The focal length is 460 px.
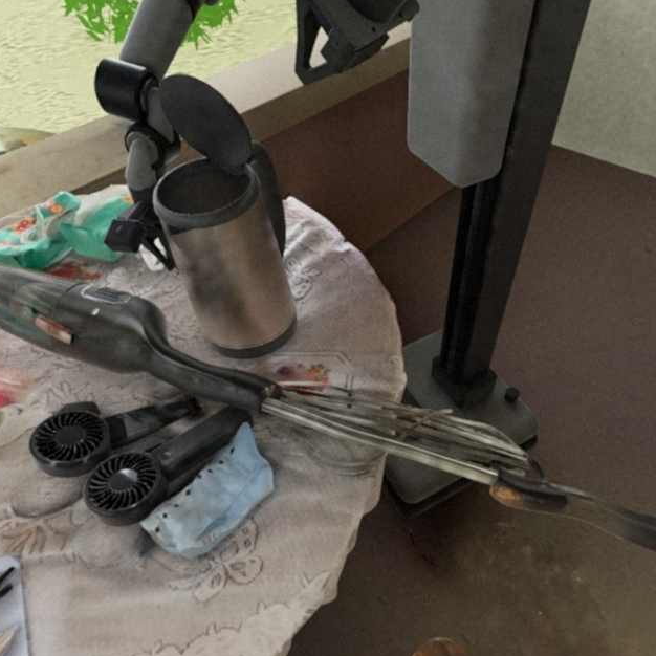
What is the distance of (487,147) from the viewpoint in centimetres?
71.6

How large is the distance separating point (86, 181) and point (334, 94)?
2.596 ft

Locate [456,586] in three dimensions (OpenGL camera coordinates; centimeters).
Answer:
(34.9, -70.2, -112.5)

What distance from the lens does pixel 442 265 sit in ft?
6.729

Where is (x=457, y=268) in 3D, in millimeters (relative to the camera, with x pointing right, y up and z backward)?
(302, 127, -1047)

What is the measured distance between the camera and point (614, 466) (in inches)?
51.27

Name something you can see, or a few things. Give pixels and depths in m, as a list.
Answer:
- black handheld fan (109, 485): 0.508 m
- silver kettle (249, 281): 0.589 m
- long dark appliance (84, 315): 0.614 m

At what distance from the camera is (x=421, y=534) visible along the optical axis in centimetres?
123.3

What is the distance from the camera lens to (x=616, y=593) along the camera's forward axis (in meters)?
1.059

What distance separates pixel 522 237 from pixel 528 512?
0.808 meters

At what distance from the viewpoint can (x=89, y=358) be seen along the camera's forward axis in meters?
0.619

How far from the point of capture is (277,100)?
1389 millimetres

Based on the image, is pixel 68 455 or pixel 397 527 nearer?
pixel 68 455

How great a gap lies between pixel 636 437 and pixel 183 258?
1.484 meters

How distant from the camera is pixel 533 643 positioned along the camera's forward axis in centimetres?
100.7

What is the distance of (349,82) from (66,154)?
843 mm

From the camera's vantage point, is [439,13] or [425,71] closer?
[439,13]

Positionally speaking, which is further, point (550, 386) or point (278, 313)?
point (550, 386)
